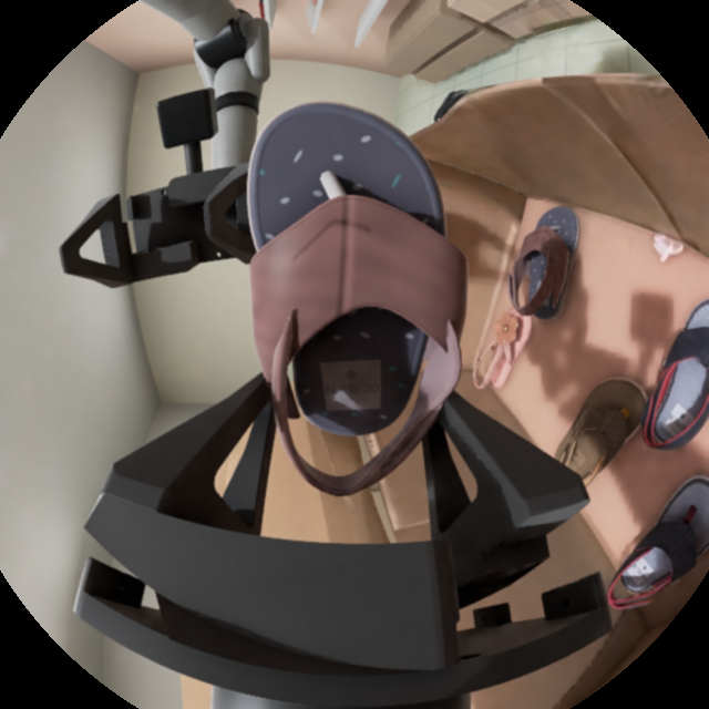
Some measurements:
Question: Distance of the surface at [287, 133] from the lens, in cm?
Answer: 6.7 cm

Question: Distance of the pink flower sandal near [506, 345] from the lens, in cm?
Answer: 33.0 cm

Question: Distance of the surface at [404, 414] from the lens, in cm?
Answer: 33.6 cm

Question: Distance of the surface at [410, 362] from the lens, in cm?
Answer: 11.3 cm

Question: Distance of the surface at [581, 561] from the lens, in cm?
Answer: 16.3 cm

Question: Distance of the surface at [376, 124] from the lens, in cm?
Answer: 6.6 cm

